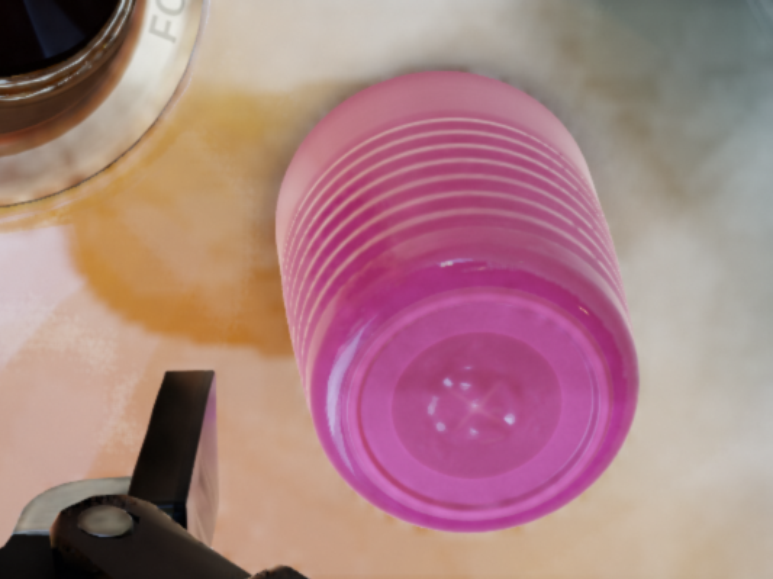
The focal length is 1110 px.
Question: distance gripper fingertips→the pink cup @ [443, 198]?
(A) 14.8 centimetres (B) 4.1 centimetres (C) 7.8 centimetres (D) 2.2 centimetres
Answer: (B) 4.1 centimetres

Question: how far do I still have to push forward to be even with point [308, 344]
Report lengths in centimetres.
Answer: 2.8 centimetres.

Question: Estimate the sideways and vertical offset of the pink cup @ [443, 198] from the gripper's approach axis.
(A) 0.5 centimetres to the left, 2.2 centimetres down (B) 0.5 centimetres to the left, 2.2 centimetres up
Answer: (B) 0.5 centimetres to the left, 2.2 centimetres up

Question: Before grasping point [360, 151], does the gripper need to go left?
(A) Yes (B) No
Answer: (A) Yes

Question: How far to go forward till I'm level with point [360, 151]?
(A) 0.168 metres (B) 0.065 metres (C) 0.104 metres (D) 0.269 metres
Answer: (B) 0.065 metres

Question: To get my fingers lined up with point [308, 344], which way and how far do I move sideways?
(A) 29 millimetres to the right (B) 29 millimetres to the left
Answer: (B) 29 millimetres to the left

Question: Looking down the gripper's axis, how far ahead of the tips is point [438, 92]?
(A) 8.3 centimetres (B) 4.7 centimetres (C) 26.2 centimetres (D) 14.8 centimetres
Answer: (A) 8.3 centimetres

